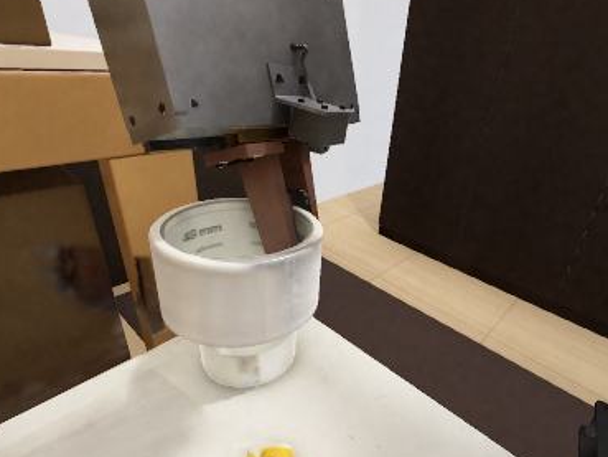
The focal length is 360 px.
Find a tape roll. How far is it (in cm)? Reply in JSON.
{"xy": [229, 281], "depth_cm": 16.3}
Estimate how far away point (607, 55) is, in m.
1.30
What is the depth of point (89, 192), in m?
1.41
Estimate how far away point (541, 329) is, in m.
1.62
